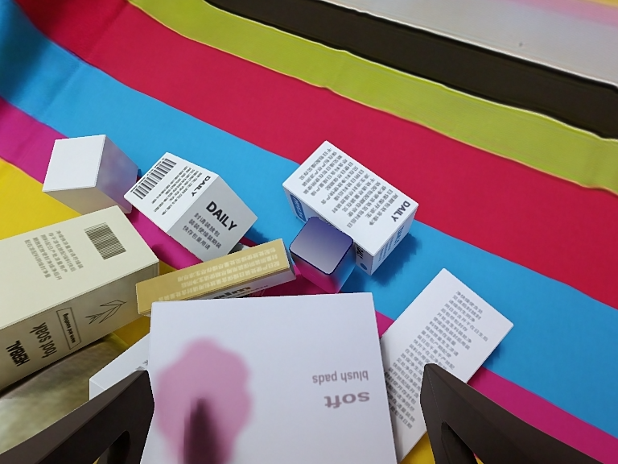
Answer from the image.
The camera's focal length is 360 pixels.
Prompt: Hey, which is nearer the camera, the point at (376, 398) or the white box at (191, 211)?
Response: the point at (376, 398)

Prompt: Hey, which is nearer the camera, the dark blue block at (325, 243) or the point at (174, 370)?
Response: the point at (174, 370)

Prompt: Hey, which is nearer the camera, the point at (236, 321) or the point at (14, 293)?
Response: the point at (236, 321)

